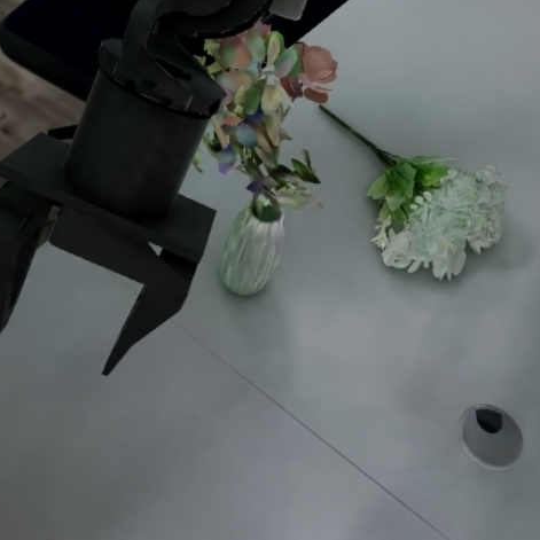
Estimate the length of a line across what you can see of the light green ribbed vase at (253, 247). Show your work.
True size ≈ 5.6 cm
Opposite edges: (226, 241), (279, 254)
Size in the image = √((279 − 226)² + (254 − 241)²) = 55 px
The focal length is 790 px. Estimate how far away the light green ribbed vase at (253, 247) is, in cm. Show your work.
Distance = focal length × true size ÷ size in the image = 790 × 5.6 ÷ 55 = 80.4 cm
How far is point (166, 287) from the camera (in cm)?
37.9
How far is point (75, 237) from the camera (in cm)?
37.1
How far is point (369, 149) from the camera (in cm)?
99.5
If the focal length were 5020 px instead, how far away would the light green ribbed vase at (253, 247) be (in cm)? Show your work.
Distance = focal length × true size ÷ size in the image = 5020 × 5.6 ÷ 55 = 511.1 cm
